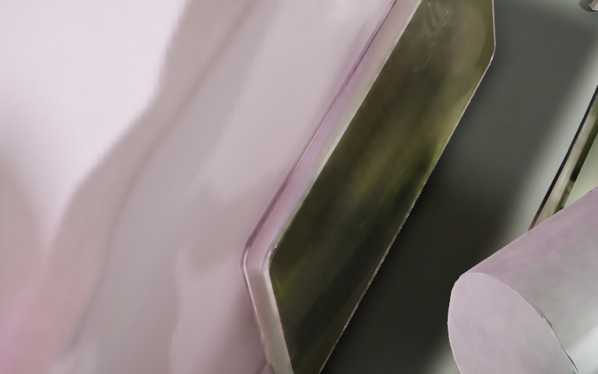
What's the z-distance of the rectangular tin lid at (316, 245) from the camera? It's 37.5 in away.
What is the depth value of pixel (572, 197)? It's 42.0 in away.
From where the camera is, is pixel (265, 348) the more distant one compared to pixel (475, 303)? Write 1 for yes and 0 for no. 1
